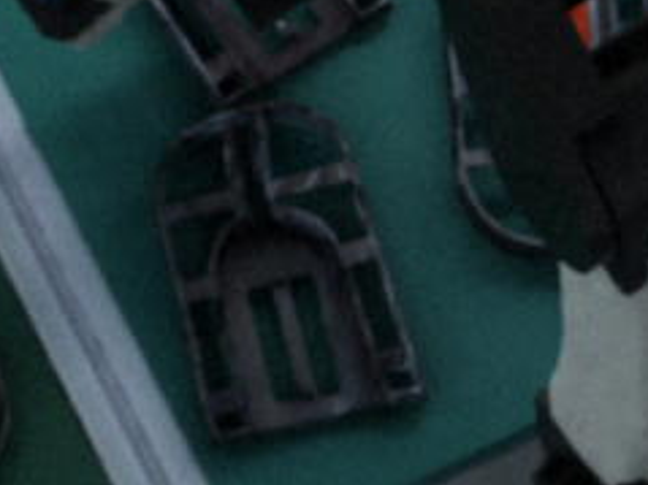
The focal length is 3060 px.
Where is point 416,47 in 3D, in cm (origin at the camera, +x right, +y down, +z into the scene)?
(4.5, -9.5, 148.8)

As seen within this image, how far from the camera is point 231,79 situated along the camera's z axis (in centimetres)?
148.5

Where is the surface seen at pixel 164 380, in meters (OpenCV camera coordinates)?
(-0.074, 0.064, 1.424)

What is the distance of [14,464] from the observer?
1418 millimetres

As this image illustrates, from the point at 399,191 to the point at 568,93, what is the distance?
468 millimetres

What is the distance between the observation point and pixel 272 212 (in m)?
1.45

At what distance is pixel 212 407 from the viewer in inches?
54.98

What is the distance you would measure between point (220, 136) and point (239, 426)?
0.15 meters

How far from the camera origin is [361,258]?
1.42m

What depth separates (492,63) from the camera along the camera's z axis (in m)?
0.99

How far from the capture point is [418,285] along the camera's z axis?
1438 mm

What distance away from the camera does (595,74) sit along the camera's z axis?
3.264ft

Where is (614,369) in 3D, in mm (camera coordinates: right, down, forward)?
(108, 47, 1149)

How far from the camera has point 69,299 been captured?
1.45 meters
